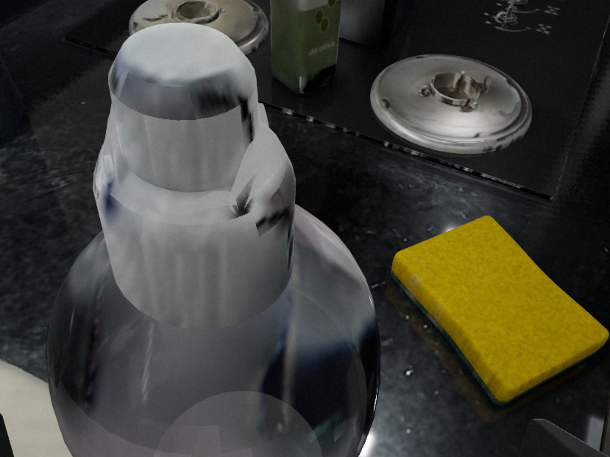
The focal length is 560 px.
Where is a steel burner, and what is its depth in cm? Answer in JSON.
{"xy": [447, 119], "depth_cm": 44.8}
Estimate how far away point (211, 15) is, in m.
0.524
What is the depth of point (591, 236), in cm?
39.4
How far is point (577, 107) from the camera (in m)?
0.482
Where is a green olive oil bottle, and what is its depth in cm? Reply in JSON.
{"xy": [313, 23], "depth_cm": 42.8}
